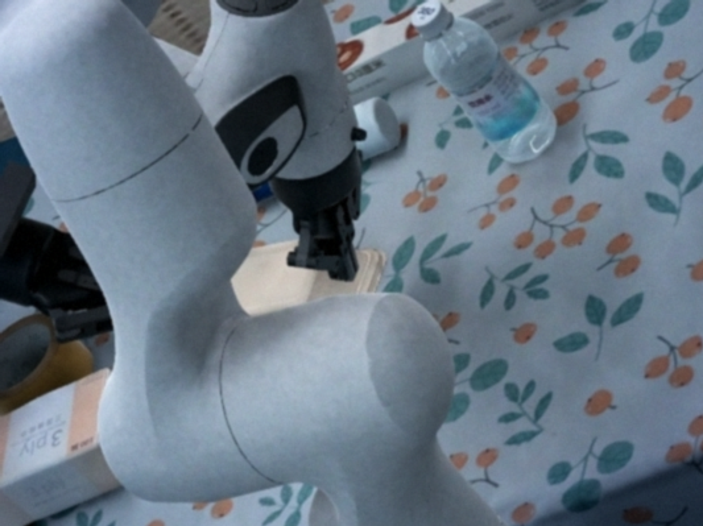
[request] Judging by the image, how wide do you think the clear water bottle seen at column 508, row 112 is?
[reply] 0.2 ft.
